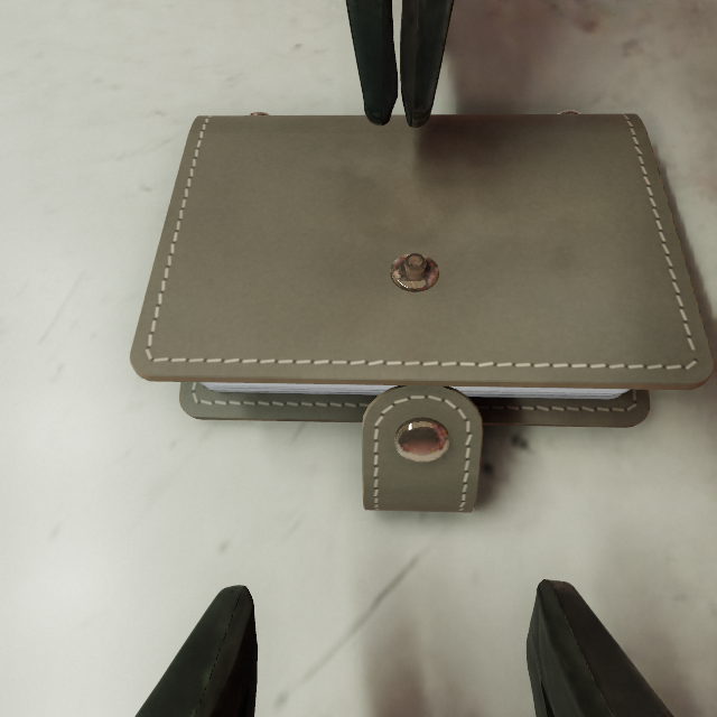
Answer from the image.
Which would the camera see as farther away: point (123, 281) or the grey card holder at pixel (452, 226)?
Point (123, 281)

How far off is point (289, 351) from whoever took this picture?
12.1 cm

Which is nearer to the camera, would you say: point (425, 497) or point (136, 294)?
Point (425, 497)

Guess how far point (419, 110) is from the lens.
11.8 cm

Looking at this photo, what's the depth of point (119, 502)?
14.9 cm

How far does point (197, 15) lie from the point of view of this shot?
18.7 cm

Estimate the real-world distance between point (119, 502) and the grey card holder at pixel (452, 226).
9.4 cm

